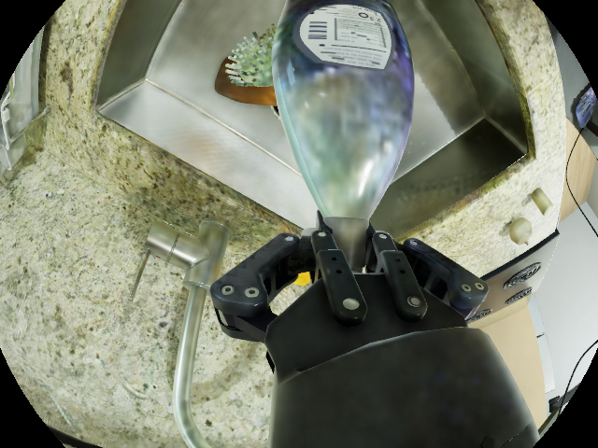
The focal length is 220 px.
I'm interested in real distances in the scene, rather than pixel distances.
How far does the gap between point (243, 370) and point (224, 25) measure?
534 mm

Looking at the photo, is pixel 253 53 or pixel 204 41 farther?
pixel 204 41

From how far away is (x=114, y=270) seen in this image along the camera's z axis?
23.8 cm

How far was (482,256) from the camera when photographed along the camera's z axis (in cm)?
39.6

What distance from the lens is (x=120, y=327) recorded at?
0.680 feet

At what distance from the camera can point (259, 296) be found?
79 millimetres

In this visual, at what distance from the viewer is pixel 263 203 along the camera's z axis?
33.1cm

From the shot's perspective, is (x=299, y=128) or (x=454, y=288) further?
(x=299, y=128)

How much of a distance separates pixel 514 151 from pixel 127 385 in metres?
0.662

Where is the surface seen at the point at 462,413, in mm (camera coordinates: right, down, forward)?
(27, 32, 20)

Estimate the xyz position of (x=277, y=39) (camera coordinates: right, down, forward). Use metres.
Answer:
(-0.016, -0.137, 0.125)

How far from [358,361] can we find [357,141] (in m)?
0.118

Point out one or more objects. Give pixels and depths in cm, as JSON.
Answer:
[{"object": "tap", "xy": [185, 256], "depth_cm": 26.6}, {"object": "small pale cylinder", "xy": [547, 207], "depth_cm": 20.5}, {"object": "onion", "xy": [518, 235], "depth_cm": 27.9}, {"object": "green scrub brush", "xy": [251, 71], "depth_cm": 17.7}]

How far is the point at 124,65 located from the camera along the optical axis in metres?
0.186

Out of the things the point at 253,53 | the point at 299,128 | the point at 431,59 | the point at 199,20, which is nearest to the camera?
the point at 299,128

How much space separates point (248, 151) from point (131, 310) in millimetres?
317

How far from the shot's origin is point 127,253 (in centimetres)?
26.3

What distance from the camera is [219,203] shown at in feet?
0.983
